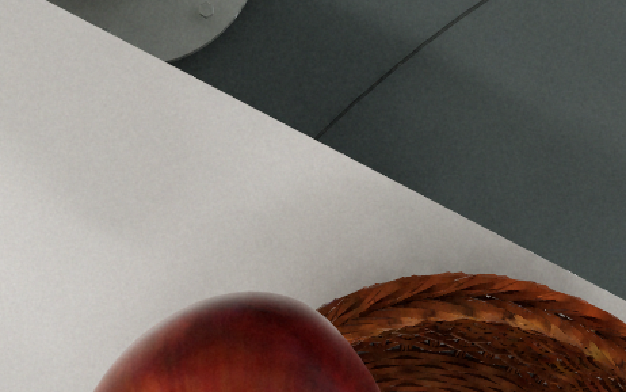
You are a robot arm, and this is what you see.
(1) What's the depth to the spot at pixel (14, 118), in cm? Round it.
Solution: The depth is 28 cm.
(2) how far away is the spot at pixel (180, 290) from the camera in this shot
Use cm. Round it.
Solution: That's 29 cm.
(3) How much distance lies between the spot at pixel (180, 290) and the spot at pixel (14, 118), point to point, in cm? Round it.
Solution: About 11 cm.
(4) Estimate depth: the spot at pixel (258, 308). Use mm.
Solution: Its depth is about 146 mm.
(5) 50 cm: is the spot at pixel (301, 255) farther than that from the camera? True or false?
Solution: false
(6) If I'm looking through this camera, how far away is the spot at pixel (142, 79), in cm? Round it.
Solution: About 29 cm.
